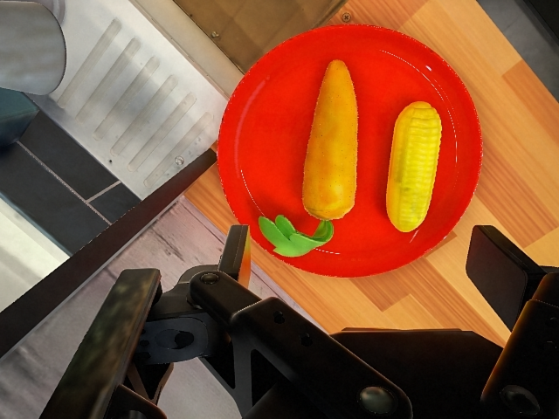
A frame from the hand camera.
The Euclidean distance from the toy vegetable located at 324,150 to the yellow corn located at 420,153 measures 6.1cm.
The spot at pixel 254,260 and the spot at pixel 534,60 sit about 71.7cm from each other.
The depth of the toy vegetable located at 324,150 exceeds that of the spot at pixel 33,34 by 10.6cm.
The distance separating the spot at pixel 26,322 and the spot at pixel 33,34 is roughly 11.0cm.
Comparing the yellow corn located at 420,153 and the spot at pixel 254,260, the smaller distance from the camera belongs to the yellow corn located at 420,153.
Between the spot at pixel 499,181 and the spot at pixel 522,348, the one that comes first in depth is the spot at pixel 522,348.
The camera is separated from the spot at pixel 291,72 by 28.2cm.
The estimated depth of the spot at pixel 26,322 from the camera is 14.0cm.
